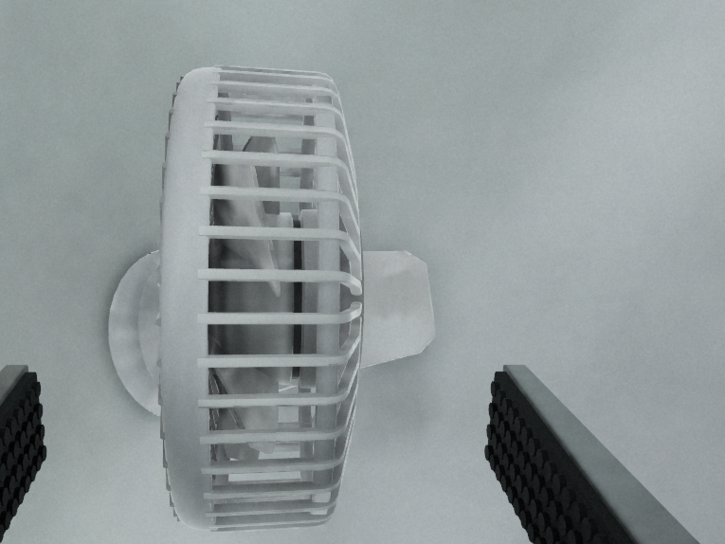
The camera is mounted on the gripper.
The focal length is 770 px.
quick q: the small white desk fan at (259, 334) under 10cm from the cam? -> No
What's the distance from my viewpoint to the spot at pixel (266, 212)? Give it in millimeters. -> Its depth is about 227mm.
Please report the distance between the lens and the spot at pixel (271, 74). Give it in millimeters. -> Close to 199mm.
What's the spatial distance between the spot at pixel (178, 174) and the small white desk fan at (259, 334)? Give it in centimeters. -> 5.5cm or so.
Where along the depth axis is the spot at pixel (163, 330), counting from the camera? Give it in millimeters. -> I'd say 162mm.
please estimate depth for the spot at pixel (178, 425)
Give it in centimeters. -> That's 16.6cm.
